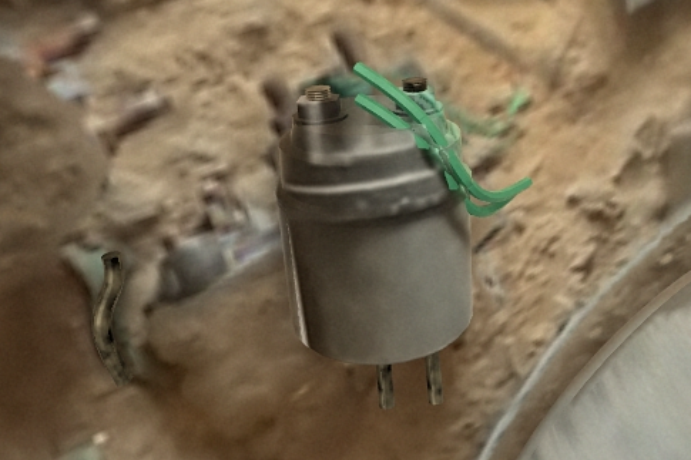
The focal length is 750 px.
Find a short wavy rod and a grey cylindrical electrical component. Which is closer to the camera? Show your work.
Short wavy rod: at (107, 352), depth: about 24.0 cm
Grey cylindrical electrical component: at (354, 296), depth: about 21.4 cm
Comparison: 21.4 < 24.0
Answer: grey cylindrical electrical component
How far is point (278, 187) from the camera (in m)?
0.23
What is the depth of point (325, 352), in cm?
22.6
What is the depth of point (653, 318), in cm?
30.5
